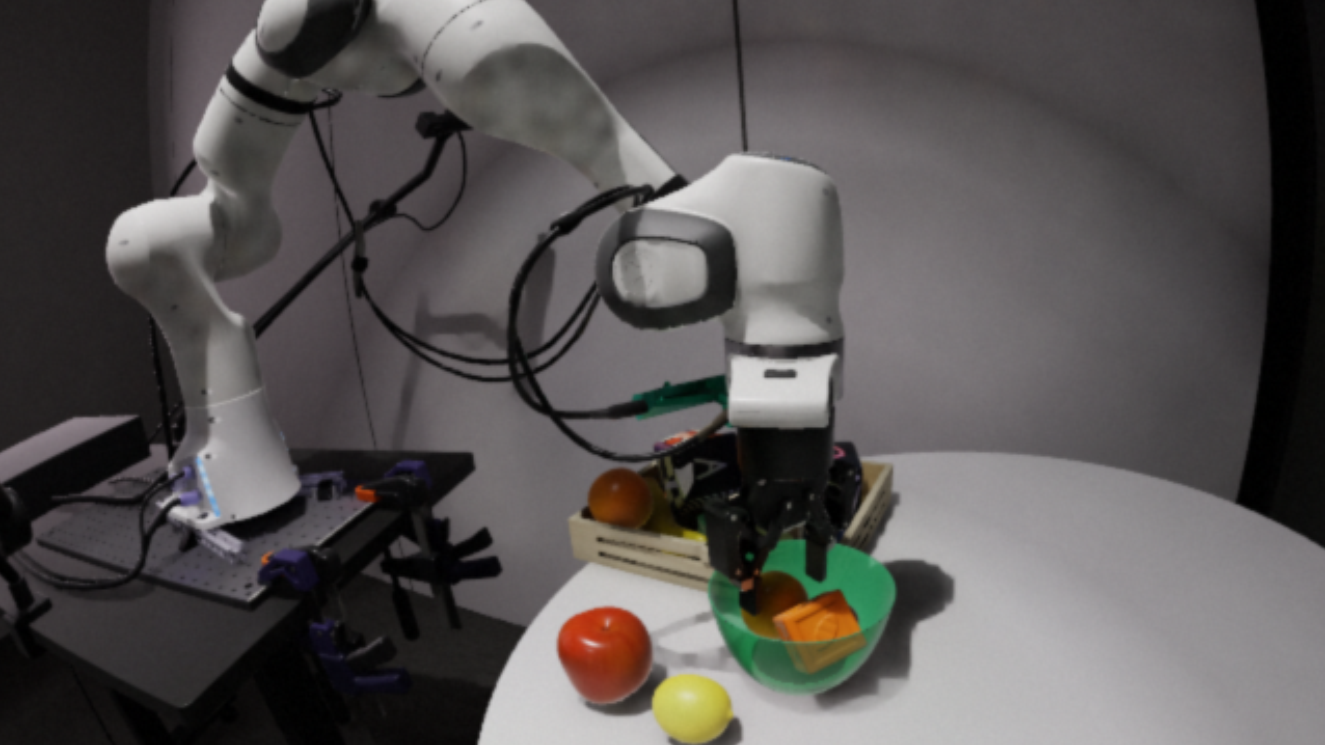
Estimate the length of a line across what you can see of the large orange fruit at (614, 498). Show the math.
True size ≈ 7.1 cm
Edge pixels: (587, 498), (652, 498)
Apparent size = 652 - 587 = 65 px
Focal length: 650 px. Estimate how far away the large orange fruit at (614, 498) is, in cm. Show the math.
Depth = focal length * true size / apparent size = 650 * 7.1 / 65 = 71.0 cm
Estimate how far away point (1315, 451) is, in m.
0.722
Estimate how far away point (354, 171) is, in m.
1.496
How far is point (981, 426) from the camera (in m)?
1.103
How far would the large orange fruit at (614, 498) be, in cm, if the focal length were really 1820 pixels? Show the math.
Depth = focal length * true size / apparent size = 1820 * 7.1 / 65 = 198.8 cm
